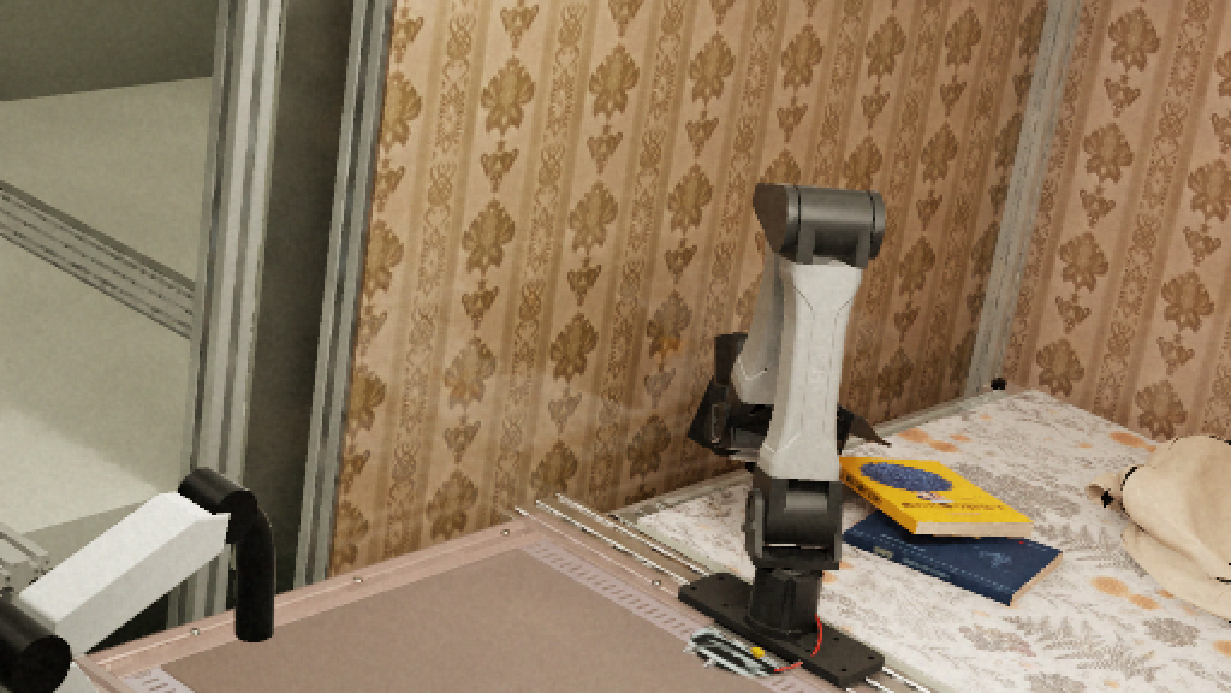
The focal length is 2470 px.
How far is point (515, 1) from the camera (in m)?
2.189
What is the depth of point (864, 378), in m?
2.840
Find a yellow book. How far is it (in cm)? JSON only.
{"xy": [929, 504], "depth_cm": 249.7}
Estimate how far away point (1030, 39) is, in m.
2.844
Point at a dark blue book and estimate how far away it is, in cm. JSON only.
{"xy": [1001, 581], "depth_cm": 240.3}
